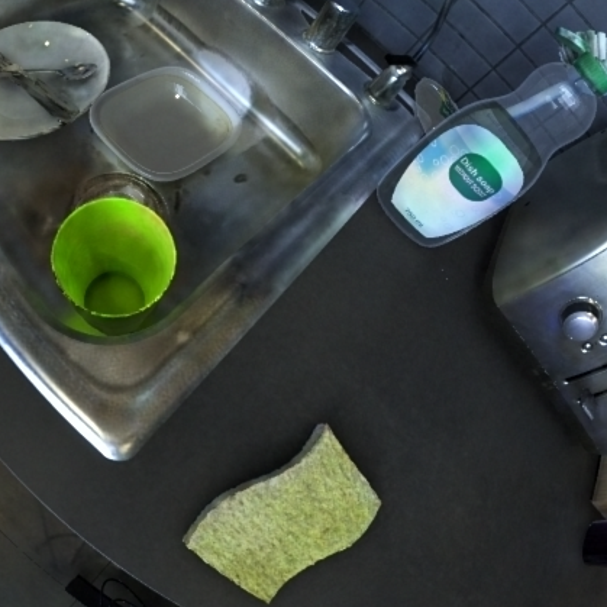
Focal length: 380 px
Input: For this image, determine the depth of the yellow sponge located at 297,513.
Output: About 206 mm.
Input: What's the depth of the clear dish soap bottle located at 420,186 in this frame?
Output: About 291 mm.
Input: Camera-to-translucent lid located at 160,125 range?
Output: About 374 mm.
